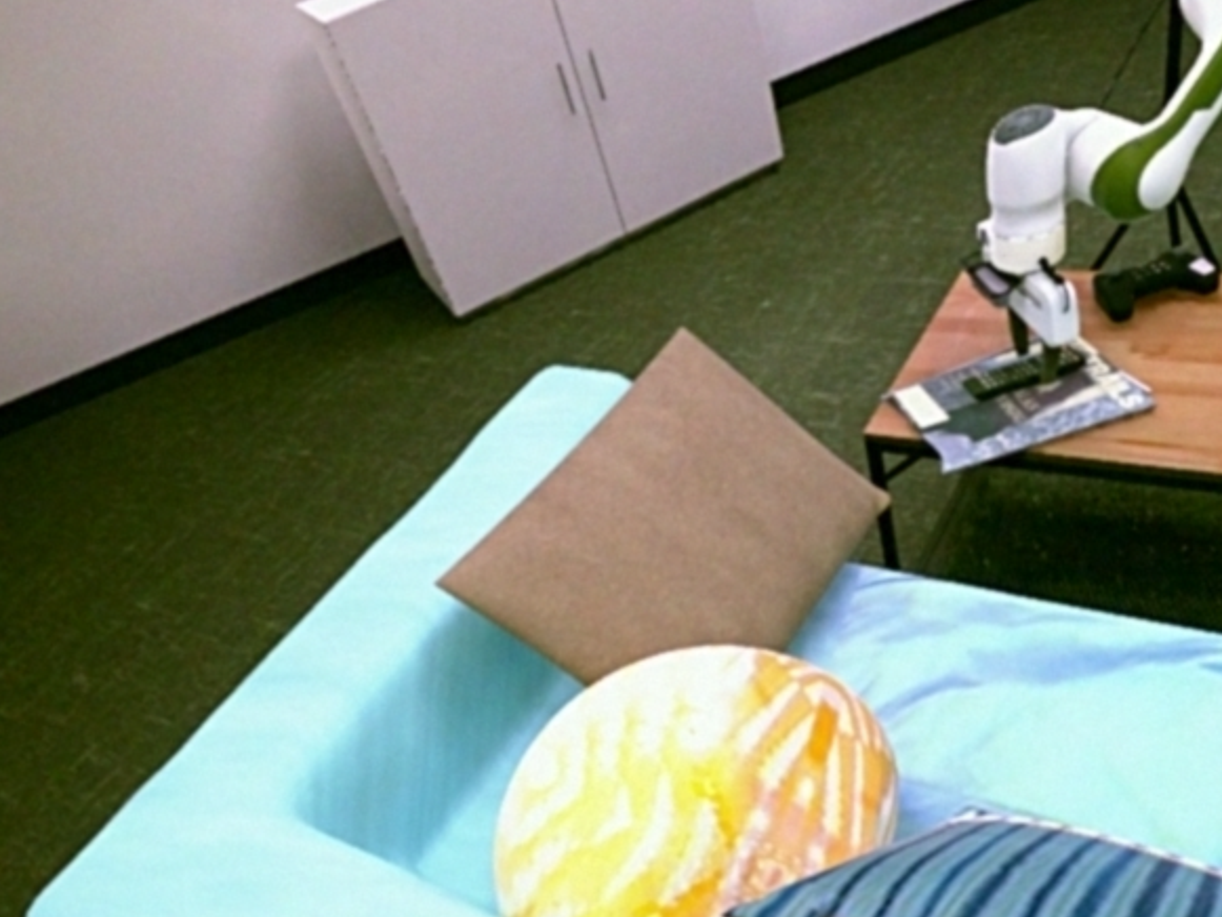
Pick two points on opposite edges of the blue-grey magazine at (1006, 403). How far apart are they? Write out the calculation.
Physical size ≈ 28.1 cm
Opposite edges: (917, 432), (1116, 368)
Size in the image = √((1116 - 917)² + (432 - 368)²) = 209 px
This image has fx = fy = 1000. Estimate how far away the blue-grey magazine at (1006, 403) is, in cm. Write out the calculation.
Depth = focal length · physical size / size in the image = 1000 · 28.1 / 209 = 134.4 cm
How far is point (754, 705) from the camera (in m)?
0.87
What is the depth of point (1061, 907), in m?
0.61
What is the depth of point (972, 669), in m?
1.09
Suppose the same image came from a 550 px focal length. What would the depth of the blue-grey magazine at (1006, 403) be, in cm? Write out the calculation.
Depth = focal length · physical size / size in the image = 550 · 28.1 / 209 = 73.9 cm
